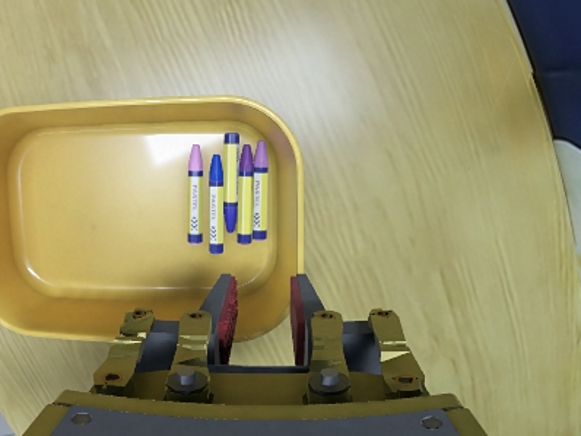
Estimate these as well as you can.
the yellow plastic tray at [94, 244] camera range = 0.32 metres
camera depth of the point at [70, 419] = 0.08 metres
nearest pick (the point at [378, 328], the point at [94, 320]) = the point at [378, 328]
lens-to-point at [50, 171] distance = 0.31 metres
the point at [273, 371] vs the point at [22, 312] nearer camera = the point at [273, 371]
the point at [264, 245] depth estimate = 0.34 metres
